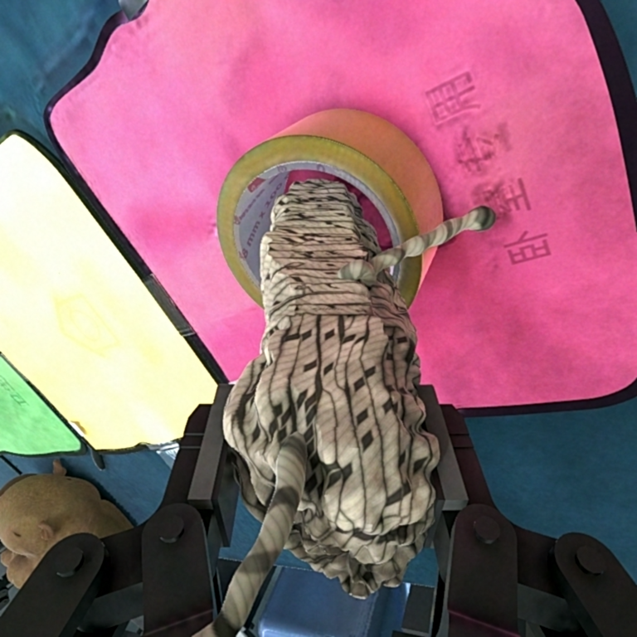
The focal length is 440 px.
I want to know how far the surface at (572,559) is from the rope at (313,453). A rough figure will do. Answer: It comes to 5 centimeters.
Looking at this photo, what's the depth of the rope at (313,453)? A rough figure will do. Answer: It's 10 centimeters away.
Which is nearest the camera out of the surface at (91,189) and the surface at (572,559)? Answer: The surface at (572,559).
